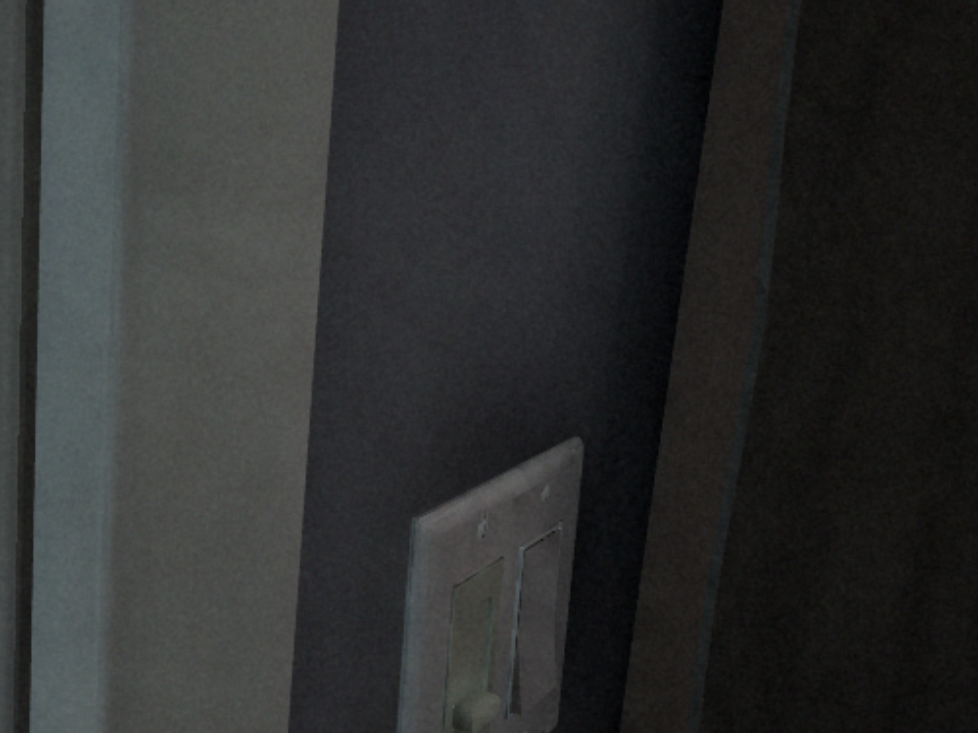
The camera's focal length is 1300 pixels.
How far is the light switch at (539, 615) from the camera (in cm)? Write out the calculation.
Physical size ≈ 6.3 cm
Endpoints: (532, 707), (546, 537)
Apparent size = √((546 - 532)² + (707 - 537)²) = 171 px
Depth = focal length · physical size / apparent size = 1300 · 6.3 / 171 = 47.9 cm
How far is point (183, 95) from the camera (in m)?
0.235
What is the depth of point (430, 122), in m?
0.365
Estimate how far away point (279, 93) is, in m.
0.257
